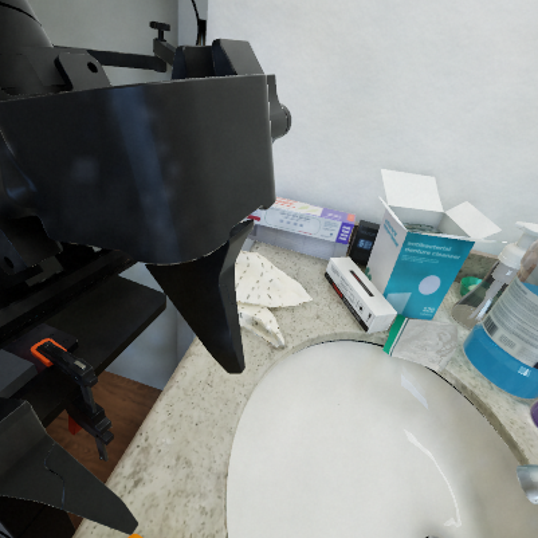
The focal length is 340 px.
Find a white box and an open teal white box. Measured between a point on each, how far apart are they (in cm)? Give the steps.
White box: at (357, 291), depth: about 54.9 cm
Open teal white box: at (429, 259), depth: about 51.1 cm
Offset in the image plane: about 11.1 cm
Depth offset = 54.9 - 51.1 = 3.8 cm
Total distance = sqrt(offset in the image plane^2 + depth offset^2) = sqrt(11.1^2 + 3.8^2) = 11.7 cm
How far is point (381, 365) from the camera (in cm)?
55.6
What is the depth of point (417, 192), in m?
0.581
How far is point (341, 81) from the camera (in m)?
0.578
